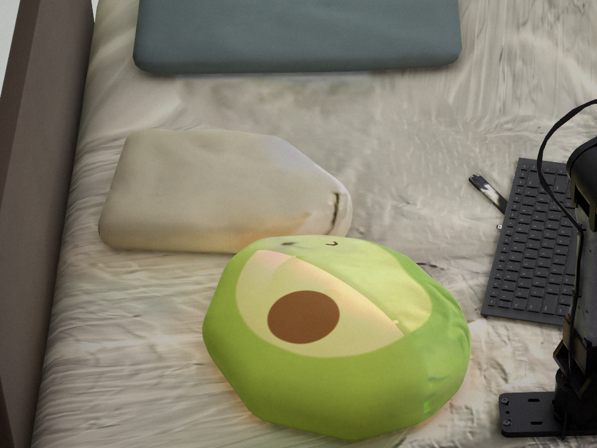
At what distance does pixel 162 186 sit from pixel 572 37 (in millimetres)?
756

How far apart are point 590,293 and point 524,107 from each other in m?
0.71

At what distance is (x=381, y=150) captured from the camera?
9.794 feet

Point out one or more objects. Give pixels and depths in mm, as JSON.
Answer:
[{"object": "pillow", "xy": [211, 178], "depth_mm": 2839}, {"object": "long black bar", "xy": [501, 206], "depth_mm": 2870}, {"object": "green avocado plush", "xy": [277, 317], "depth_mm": 2576}]

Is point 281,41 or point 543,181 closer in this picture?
point 543,181

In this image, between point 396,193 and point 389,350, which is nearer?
point 389,350

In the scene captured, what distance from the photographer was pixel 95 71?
3187mm

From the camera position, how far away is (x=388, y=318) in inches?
100.88

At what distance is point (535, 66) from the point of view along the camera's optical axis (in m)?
3.13

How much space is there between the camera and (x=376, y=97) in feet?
10.12

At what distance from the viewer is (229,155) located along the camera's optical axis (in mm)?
2879

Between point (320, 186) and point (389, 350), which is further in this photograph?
point (320, 186)

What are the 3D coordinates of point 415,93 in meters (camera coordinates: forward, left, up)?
(3.088, -0.181, 0.201)

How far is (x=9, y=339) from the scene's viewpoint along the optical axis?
2.52 m

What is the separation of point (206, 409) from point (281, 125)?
60.3cm

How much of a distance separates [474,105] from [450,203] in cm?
23.5

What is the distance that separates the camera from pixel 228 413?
2588 mm

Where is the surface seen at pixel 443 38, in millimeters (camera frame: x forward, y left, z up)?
(3125, -227, 289)
